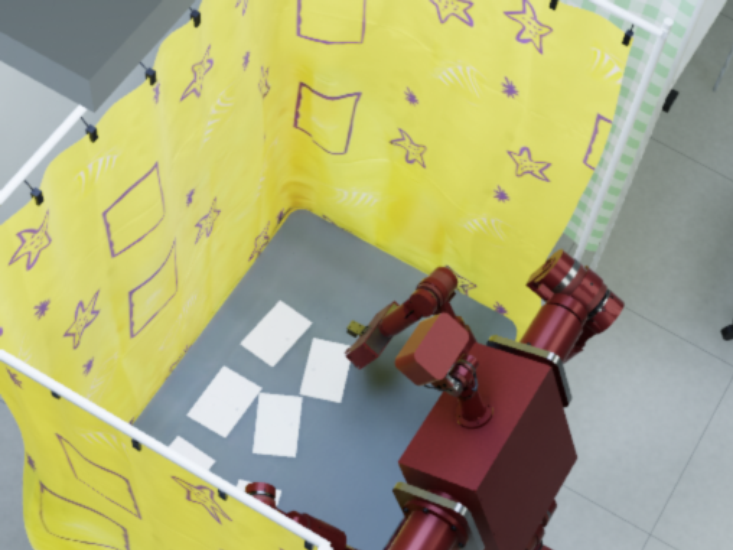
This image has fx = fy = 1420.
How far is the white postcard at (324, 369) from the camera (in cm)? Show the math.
Real size ≈ 9.4 cm
Edges: (306, 365), (347, 375)
Size in the image = √((347 − 306)² + (375 − 365)²) = 42 px
Depth = focal length × real size ÷ size in the image = 1420 × 9.4 ÷ 42 = 317.8 cm
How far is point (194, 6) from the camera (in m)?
4.187
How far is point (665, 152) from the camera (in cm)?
447.1
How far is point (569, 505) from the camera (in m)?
3.873
